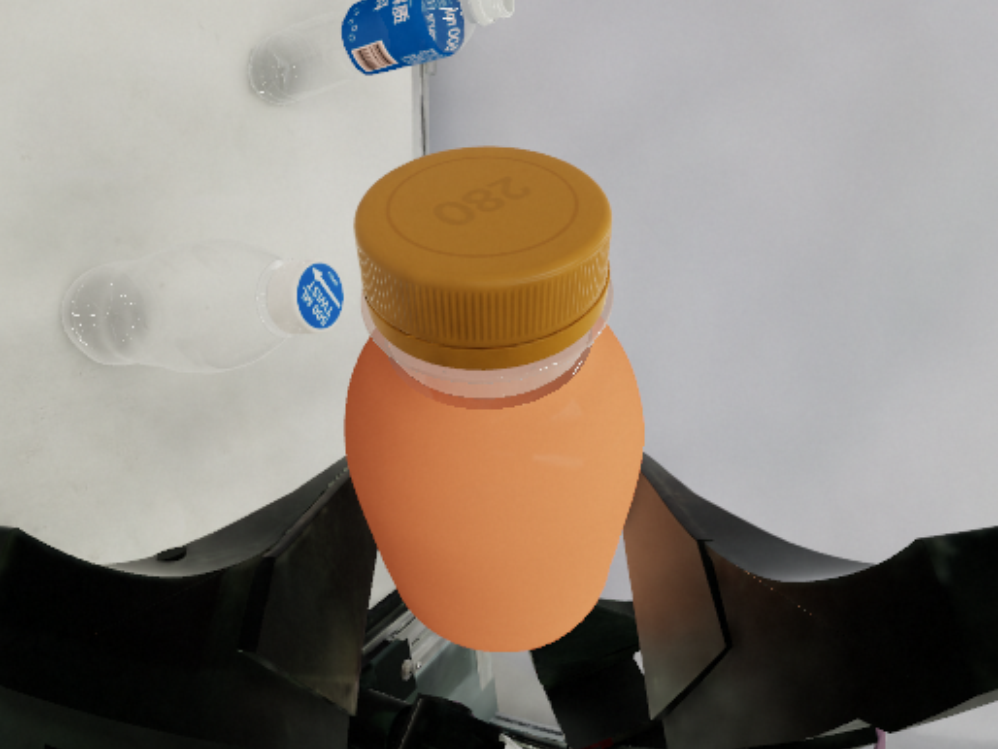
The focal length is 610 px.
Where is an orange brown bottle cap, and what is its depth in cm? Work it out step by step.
Pixel: (499, 222)
Endpoints: (355, 246), (609, 246)
Apparent size = 609 − 355 = 254 px
True size ≈ 3.6 cm
Distance from the camera = focal length × true size / apparent size = 610 × 3.6 / 254 = 8.6 cm
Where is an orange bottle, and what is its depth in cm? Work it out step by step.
Pixel: (515, 542)
Endpoints: (353, 481), (644, 445)
Apparent size = √((644 − 353)² + (481 − 445)²) = 293 px
True size ≈ 5.5 cm
Distance from the camera = focal length × true size / apparent size = 610 × 5.5 / 293 = 11.5 cm
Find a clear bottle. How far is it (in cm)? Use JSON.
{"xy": [404, 18], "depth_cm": 34.1}
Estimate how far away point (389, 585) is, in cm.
60.7
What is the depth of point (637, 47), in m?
0.587
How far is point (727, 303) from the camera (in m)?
0.612
